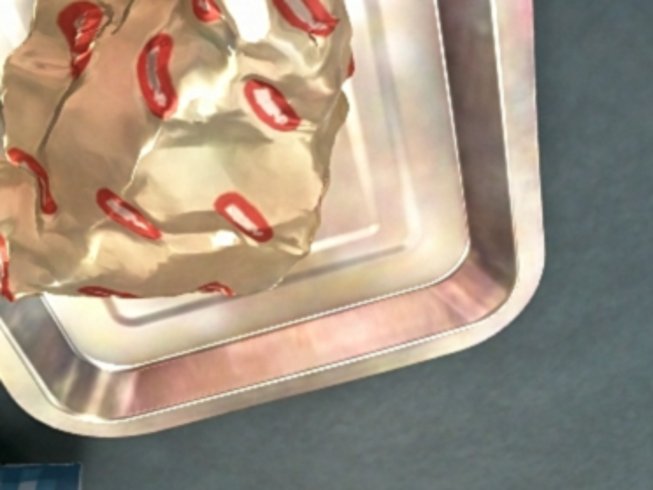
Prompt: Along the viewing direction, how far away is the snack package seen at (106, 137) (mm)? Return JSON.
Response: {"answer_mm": 185}

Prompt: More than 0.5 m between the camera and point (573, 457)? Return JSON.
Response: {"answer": false}

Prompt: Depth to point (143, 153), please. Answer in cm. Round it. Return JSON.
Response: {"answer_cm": 19}

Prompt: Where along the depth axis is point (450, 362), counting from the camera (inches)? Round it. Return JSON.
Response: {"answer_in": 12}

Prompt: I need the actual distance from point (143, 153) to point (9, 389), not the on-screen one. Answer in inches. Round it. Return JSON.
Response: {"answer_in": 5}

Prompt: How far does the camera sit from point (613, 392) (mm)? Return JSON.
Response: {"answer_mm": 347}

